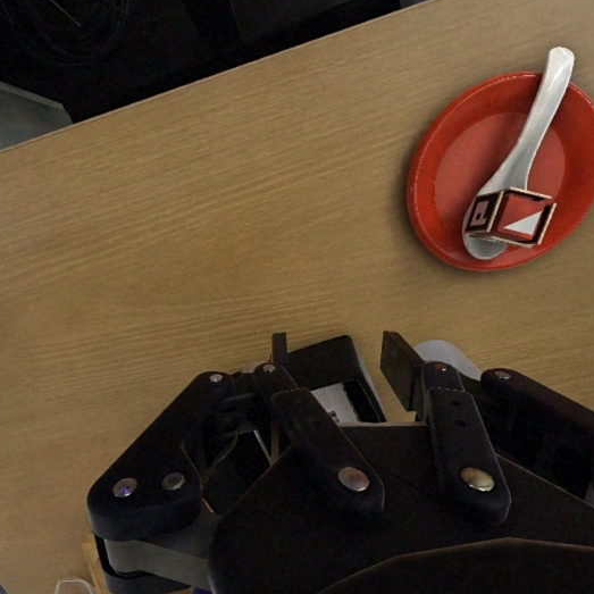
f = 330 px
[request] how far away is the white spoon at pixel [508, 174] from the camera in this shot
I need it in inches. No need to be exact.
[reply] Looks like 10 in.
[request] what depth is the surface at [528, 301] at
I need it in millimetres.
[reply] The depth is 298 mm.
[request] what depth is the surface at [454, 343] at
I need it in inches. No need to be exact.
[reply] Its depth is about 12 in.
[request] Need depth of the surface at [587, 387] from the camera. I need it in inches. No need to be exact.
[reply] I'd estimate 13 in.
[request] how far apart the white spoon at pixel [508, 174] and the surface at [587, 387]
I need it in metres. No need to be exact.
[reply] About 0.22 m.
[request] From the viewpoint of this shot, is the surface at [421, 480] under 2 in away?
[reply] No
